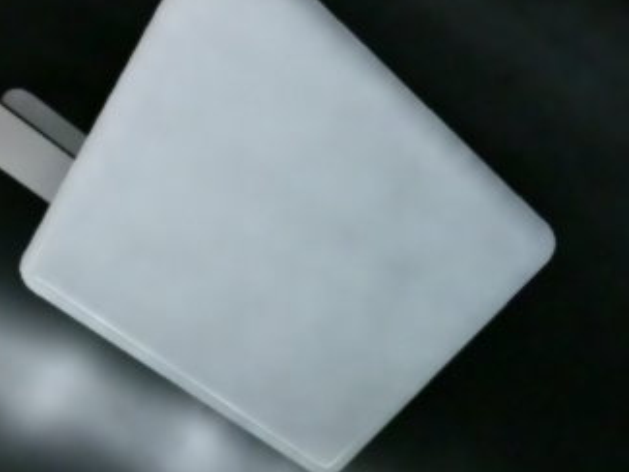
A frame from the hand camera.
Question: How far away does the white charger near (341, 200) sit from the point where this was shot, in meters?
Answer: 0.058 m.

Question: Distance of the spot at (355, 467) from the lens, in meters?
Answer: 0.088 m.

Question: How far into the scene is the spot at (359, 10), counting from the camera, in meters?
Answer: 0.078 m.

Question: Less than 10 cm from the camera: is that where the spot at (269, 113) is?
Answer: Yes.

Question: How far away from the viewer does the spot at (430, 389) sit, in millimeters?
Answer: 86 mm.

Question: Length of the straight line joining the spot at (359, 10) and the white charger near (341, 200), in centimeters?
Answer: 3.3 cm.

